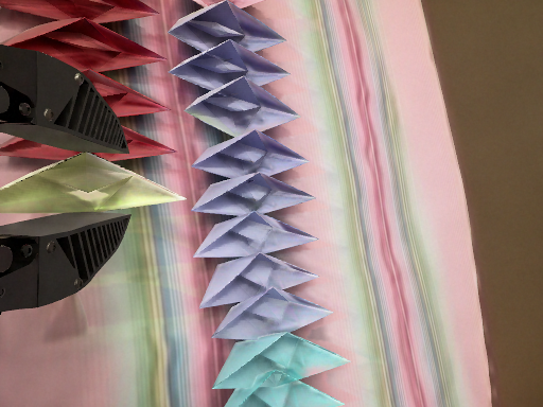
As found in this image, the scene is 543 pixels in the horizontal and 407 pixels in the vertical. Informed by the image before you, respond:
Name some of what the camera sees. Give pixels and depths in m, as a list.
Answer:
- periwinkle paper boat [240,22]: 0.265 m
- pale green paper boat [97,186]: 0.176 m
- turquoise paper boat [270,351]: 0.234 m

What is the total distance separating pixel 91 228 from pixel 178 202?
0.094 m

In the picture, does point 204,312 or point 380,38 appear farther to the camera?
point 380,38

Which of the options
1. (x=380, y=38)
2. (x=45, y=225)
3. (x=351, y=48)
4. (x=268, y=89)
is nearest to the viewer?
(x=45, y=225)

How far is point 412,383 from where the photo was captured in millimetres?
301

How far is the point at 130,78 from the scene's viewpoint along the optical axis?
0.772ft

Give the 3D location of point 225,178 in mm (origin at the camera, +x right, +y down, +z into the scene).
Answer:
(-31, -17, 255)

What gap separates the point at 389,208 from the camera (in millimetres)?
324

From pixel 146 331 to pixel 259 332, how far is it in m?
0.067

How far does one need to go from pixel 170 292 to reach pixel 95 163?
0.087 metres

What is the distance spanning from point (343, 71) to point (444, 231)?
178 millimetres

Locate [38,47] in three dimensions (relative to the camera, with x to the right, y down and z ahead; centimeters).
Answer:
(-13.0, -8.7, 21.1)

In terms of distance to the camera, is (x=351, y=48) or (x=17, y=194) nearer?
(x=17, y=194)

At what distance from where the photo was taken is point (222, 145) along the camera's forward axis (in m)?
0.237

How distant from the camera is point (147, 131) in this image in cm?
23.5

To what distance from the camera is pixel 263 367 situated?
237 millimetres

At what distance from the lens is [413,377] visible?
30.2cm

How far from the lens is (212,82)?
0.256 m
